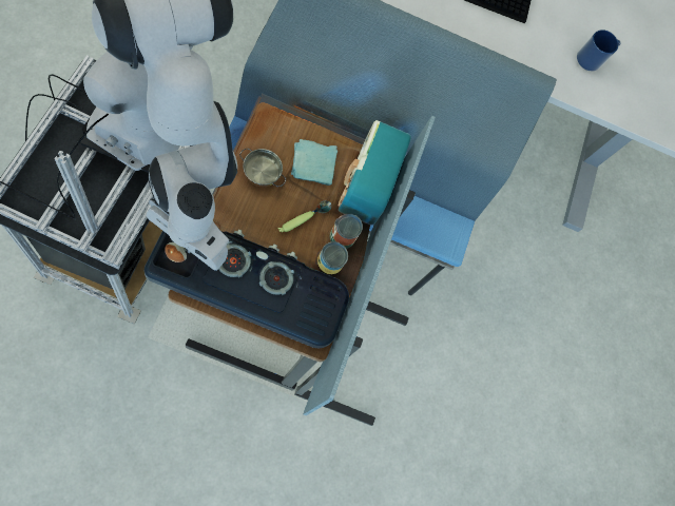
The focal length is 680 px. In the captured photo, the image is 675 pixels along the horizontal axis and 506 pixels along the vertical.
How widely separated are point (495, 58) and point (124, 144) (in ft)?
3.171

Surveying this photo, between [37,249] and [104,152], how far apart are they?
0.483 metres

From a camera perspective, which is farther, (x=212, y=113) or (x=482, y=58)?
(x=482, y=58)

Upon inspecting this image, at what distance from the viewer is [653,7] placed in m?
2.131

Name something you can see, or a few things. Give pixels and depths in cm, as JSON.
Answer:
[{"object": "spoon", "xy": [325, 205], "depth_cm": 172.7}, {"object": "round metal container", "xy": [269, 169], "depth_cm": 173.7}, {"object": "light blue folded cloth", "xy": [320, 170], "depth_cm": 175.7}, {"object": "mug", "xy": [604, 47], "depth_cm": 198.5}]

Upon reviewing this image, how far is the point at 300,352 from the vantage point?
161.3cm

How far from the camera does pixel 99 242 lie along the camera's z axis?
5.356 ft

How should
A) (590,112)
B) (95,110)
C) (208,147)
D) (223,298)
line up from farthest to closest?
(590,112) → (95,110) → (223,298) → (208,147)

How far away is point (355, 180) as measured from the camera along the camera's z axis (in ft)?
5.255

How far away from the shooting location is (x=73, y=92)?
1.712 metres

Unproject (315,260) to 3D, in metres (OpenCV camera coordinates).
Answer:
(-0.054, 0.020, 1.686)

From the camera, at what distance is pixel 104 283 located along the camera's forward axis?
2.032 m

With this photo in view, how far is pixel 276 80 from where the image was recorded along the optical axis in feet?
5.990

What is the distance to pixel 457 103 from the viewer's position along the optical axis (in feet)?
5.958

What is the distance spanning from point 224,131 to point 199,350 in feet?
3.644

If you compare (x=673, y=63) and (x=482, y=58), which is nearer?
(x=482, y=58)

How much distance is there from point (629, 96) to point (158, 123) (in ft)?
4.818

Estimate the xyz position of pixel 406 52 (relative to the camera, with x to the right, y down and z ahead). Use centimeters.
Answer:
(18.2, -52.9, 178.3)
